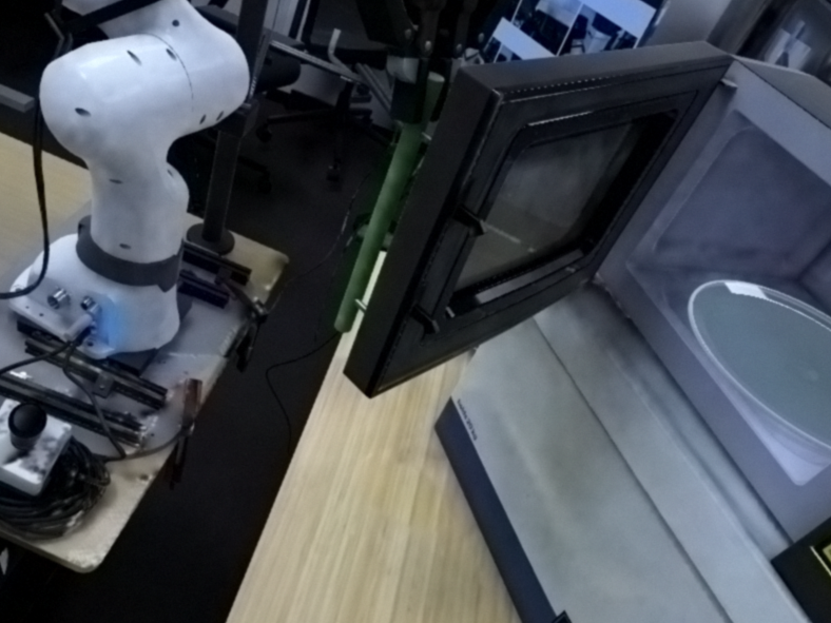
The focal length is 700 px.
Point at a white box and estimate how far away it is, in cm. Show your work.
Location: (16, 433)
Edge pixels: (6, 487), (52, 417)
Span in pixels = sqrt((52 - 6)**2 + (487 - 417)**2) = 84 px
Real span ~ 8.6 cm
Distance from the camera = focal length * real span / span in pixels = 700 * 8.6 / 84 = 71.7 cm
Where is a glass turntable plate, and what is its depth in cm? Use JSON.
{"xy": [772, 359], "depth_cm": 66.6}
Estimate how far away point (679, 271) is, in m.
0.746
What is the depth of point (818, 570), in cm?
49.6
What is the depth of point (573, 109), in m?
0.449
